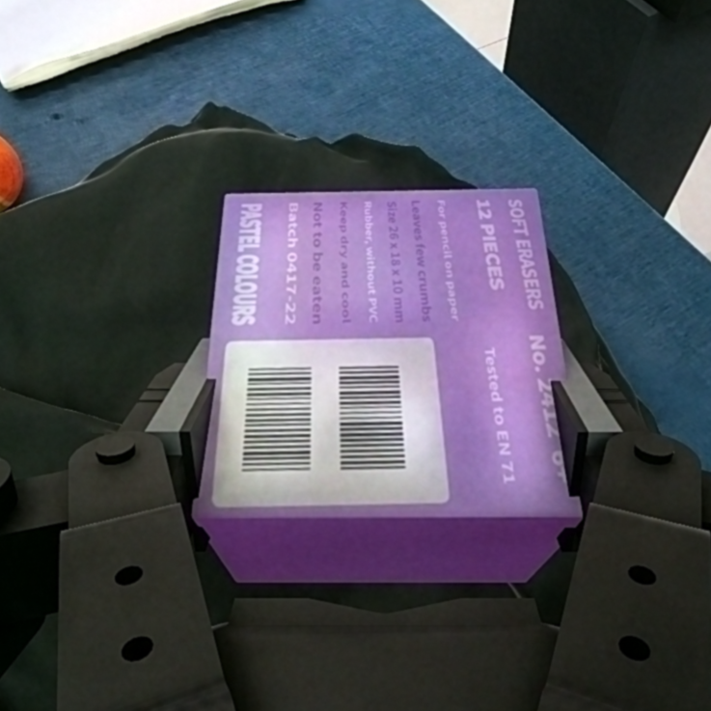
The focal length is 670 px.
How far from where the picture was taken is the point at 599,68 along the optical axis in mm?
504

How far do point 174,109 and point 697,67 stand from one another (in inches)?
16.03

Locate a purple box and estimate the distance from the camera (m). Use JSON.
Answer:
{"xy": [446, 401], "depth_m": 0.110}

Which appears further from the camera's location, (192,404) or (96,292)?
(96,292)

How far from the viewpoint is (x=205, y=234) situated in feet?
0.856

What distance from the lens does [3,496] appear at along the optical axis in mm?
87

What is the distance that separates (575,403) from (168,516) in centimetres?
6.4

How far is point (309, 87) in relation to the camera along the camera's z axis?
1.357ft

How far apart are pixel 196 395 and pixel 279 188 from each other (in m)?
0.180

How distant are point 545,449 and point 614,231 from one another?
10.79 inches

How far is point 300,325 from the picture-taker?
0.389 feet

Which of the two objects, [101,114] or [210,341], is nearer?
[210,341]

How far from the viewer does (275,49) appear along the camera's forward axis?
43.4cm

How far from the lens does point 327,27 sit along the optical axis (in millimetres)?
444

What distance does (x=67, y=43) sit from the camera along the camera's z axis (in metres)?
0.420

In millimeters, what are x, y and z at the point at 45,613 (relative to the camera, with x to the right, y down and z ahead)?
(-41, 34, 92)

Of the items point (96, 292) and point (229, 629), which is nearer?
point (229, 629)

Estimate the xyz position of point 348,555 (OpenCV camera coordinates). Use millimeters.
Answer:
(-1, 35, 120)
